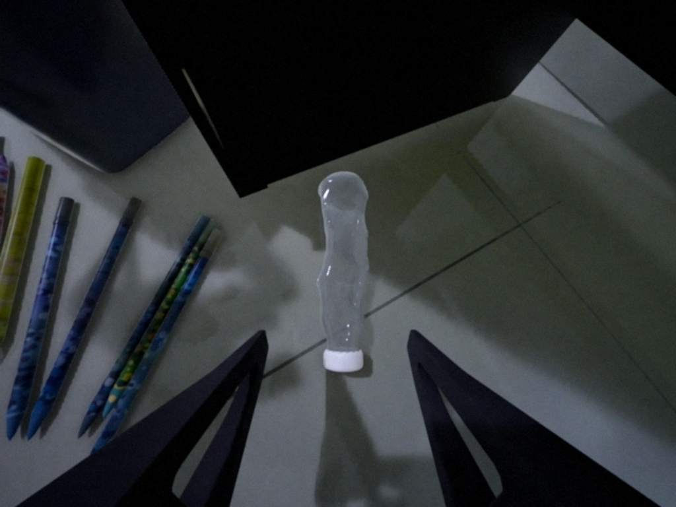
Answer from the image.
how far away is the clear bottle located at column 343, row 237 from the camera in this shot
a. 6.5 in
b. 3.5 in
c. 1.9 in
a.
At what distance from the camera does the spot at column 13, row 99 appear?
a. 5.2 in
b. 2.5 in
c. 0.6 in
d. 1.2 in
a.
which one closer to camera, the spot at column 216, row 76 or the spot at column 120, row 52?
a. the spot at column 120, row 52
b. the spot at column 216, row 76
b.
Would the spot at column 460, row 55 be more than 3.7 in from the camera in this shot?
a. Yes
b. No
a.
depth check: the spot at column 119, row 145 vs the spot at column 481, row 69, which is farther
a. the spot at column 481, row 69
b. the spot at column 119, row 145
a.
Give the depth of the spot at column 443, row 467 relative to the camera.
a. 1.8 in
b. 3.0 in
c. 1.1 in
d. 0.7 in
b.
